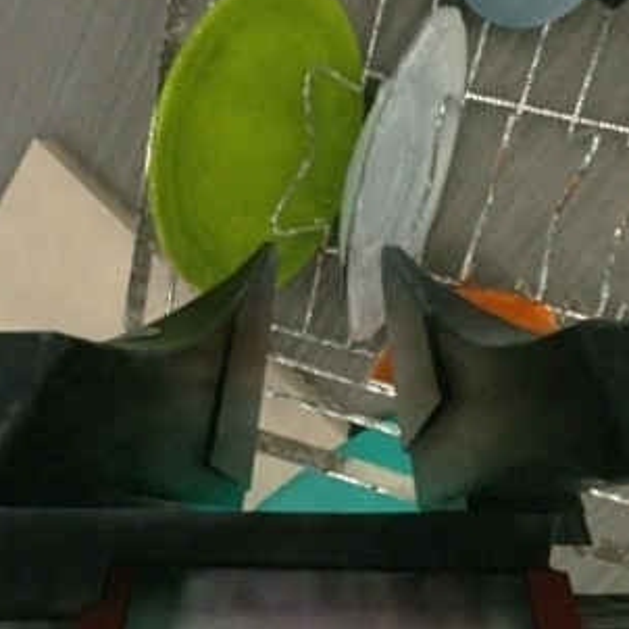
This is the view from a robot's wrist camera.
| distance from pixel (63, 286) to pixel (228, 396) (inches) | 12 |
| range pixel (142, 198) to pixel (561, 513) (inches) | 7 |
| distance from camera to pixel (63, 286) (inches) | 13 |
